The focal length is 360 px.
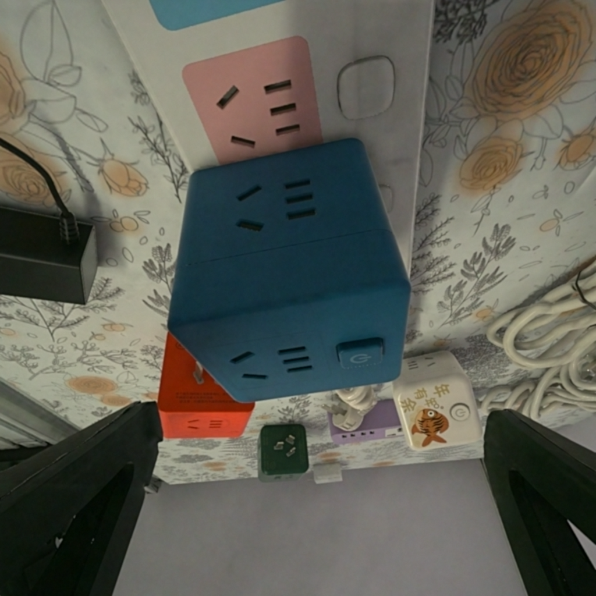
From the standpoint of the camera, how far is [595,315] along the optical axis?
218mm

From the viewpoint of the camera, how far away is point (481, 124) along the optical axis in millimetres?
147

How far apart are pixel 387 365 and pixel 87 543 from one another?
0.284 ft

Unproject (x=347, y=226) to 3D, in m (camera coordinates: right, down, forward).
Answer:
(0.013, -0.018, 0.091)

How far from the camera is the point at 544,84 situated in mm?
136

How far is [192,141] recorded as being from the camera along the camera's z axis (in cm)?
11.0

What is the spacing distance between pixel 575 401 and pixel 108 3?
442mm

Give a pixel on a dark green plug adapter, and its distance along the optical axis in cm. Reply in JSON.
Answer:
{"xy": [288, 447], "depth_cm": 43.3}

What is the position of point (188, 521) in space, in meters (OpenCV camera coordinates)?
(-0.225, 0.460, 0.743)

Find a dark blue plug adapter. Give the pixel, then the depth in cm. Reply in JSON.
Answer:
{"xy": [310, 305], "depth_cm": 8.3}

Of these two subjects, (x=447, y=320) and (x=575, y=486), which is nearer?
(x=575, y=486)

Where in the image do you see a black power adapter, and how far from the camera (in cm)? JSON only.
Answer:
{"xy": [45, 263], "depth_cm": 15.3}

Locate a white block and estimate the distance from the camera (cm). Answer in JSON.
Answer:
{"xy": [333, 468], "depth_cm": 65.6}

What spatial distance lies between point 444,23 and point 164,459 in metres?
0.603

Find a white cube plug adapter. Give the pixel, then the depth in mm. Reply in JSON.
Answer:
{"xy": [431, 390], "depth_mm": 269}

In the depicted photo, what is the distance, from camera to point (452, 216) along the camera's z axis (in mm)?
187

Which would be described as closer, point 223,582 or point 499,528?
point 223,582

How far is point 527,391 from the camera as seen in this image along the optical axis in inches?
15.64

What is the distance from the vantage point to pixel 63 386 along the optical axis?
0.313 m

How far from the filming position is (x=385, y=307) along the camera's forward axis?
3.39 inches

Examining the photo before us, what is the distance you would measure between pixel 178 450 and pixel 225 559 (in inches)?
13.90

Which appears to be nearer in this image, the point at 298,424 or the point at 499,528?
the point at 298,424
